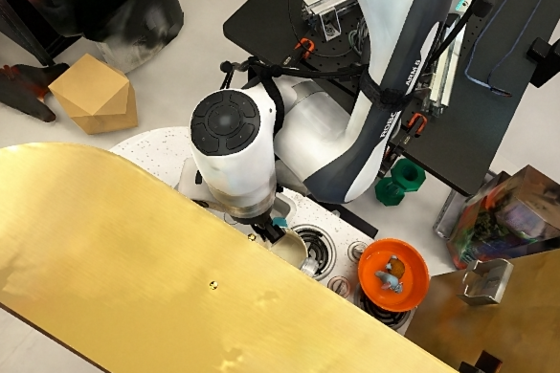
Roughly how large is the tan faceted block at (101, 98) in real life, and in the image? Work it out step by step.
Physical size ~ 24.2 cm
Endpoints: (74, 122), (126, 77)
Apparent size = sqrt((126 - 74)**2 + (122 - 77)**2) = 69 px
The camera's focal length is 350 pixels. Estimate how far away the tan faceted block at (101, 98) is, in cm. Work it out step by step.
Depth = focal length * physical size / apparent size = 350 * 24.2 / 69 = 122.8 cm
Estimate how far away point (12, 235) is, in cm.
31.5
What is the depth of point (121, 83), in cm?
122.6
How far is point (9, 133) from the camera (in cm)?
127.6
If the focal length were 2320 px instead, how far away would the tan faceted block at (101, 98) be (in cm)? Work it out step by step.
Depth = focal length * physical size / apparent size = 2320 * 24.2 / 69 = 813.7 cm
